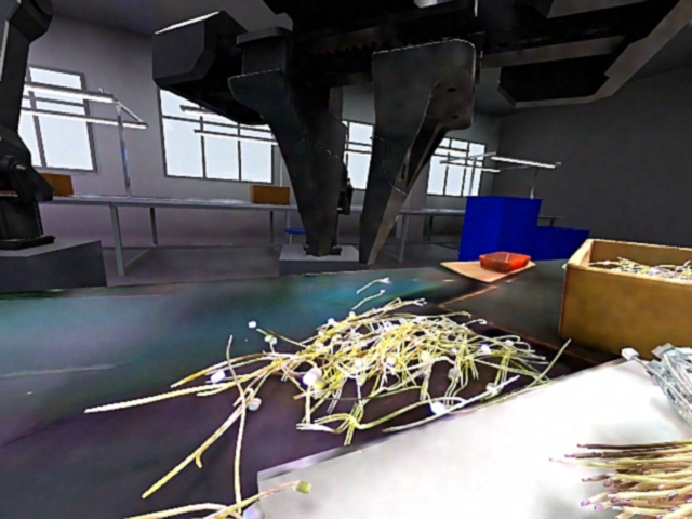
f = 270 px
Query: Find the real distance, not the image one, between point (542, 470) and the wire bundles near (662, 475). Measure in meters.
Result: 0.031
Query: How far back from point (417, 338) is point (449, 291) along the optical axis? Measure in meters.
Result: 0.121
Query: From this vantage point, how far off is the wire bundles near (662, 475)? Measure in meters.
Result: 0.077
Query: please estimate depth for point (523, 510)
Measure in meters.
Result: 0.083
